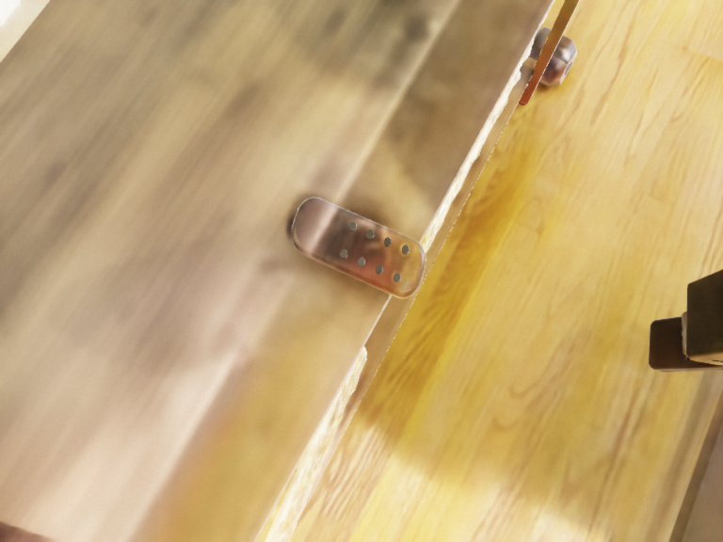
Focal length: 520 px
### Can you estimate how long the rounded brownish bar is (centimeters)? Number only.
8.6

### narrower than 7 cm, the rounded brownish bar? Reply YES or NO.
YES

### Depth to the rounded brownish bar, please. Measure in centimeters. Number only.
31.4

